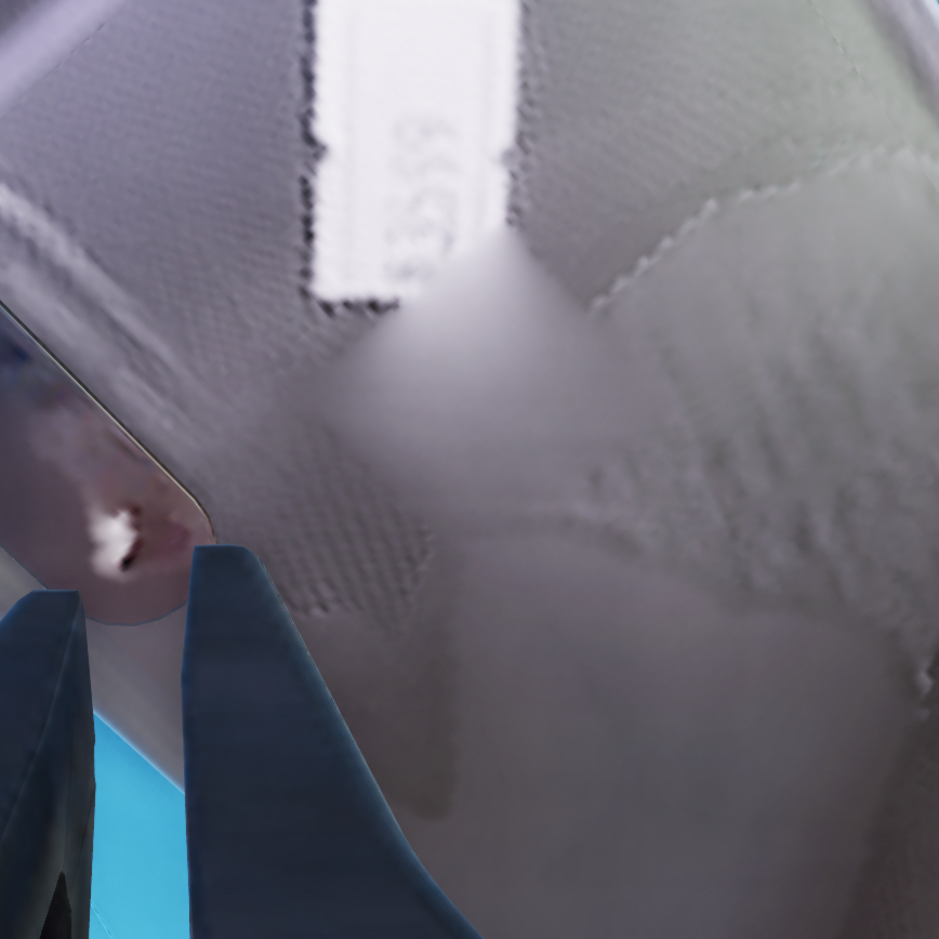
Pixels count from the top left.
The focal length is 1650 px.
Depth-wise, along the approach, the spot at pixel <748, 373> lies in front of the fingers by 1 inch.
The spot at pixel <748, 373> lies to the gripper's right.
